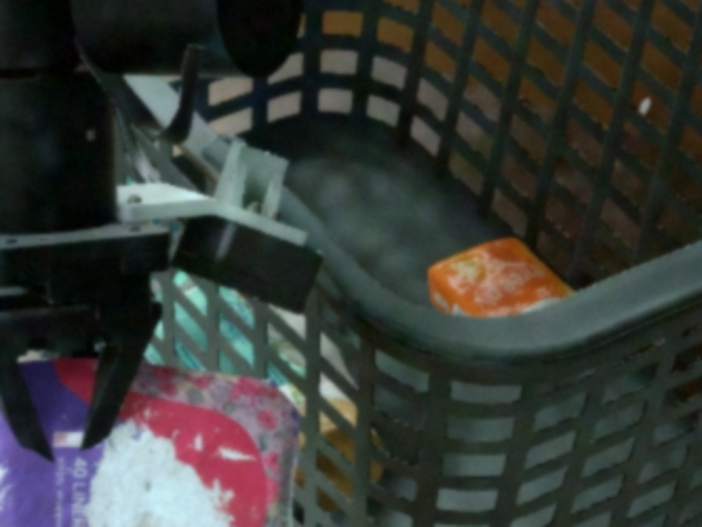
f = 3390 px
the grey plastic basket at (549, 485) distance from viewpoint	1.57 m.
camera range to the spot at (637, 123)	1.58 m.
distance from camera to the spot at (462, 226)	1.70 m.
depth reading for the spot at (439, 81)	1.69 m.
distance from camera to the spot at (218, 433)	1.21 m.
nearest to cam (the spot at (258, 321)|the spot at (321, 194))	The spot at (258, 321).
viewer distance to the spot at (663, 87)	1.55 m.
